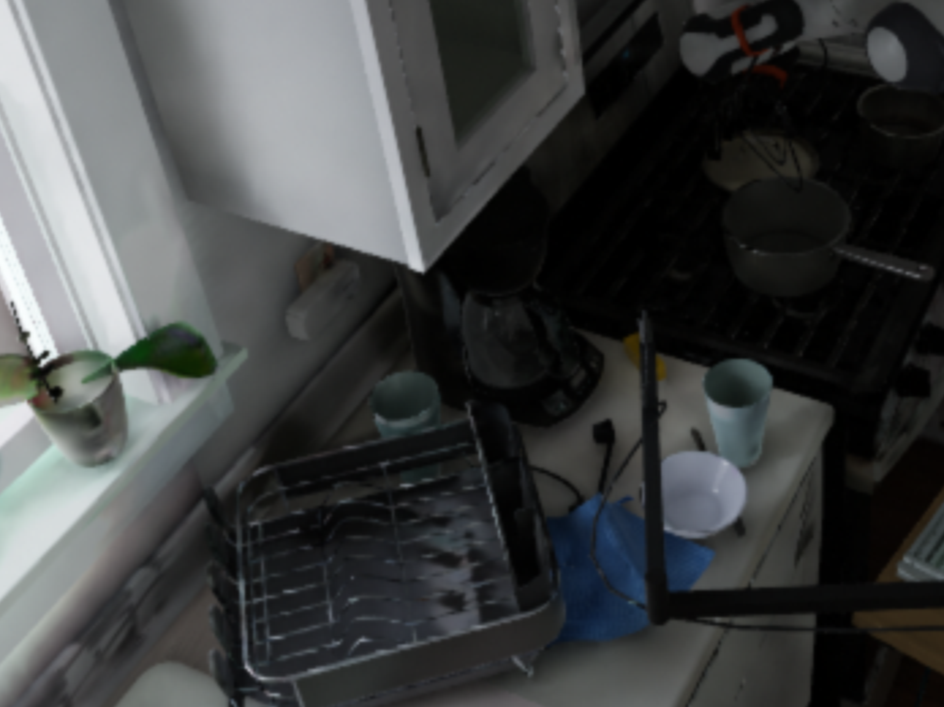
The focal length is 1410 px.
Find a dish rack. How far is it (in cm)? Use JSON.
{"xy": [466, 539], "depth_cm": 178.8}
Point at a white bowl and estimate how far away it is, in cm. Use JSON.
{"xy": [697, 496], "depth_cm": 182.5}
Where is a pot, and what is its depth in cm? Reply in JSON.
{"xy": [795, 235], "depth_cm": 218.6}
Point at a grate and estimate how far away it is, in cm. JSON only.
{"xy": [861, 382], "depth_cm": 193.0}
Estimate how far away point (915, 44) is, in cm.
160.1
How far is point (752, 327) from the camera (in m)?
2.125
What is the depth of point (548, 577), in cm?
157.5
